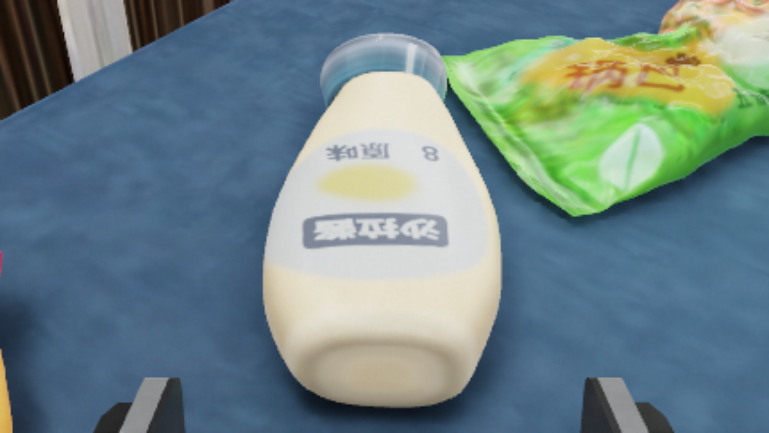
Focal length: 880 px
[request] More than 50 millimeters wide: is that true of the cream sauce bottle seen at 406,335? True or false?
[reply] True
